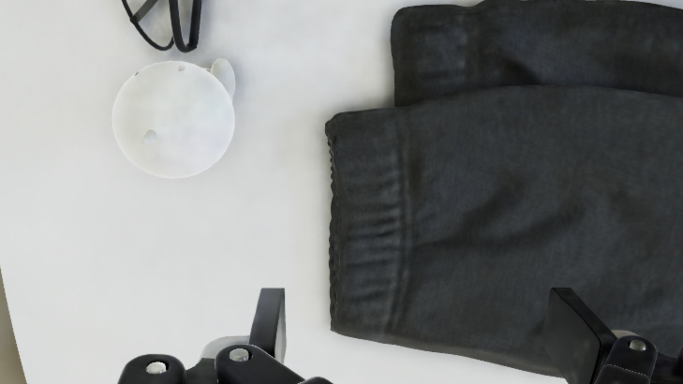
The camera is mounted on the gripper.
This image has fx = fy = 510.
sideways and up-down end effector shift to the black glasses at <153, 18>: 105 mm to the left / 101 mm up
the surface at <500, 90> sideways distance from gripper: 44 mm to the right
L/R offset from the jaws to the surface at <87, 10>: 145 mm to the left
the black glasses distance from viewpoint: 198 mm
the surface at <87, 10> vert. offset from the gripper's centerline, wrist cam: 110 mm up
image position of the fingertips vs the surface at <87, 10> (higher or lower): lower
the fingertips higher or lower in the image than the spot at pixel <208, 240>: lower
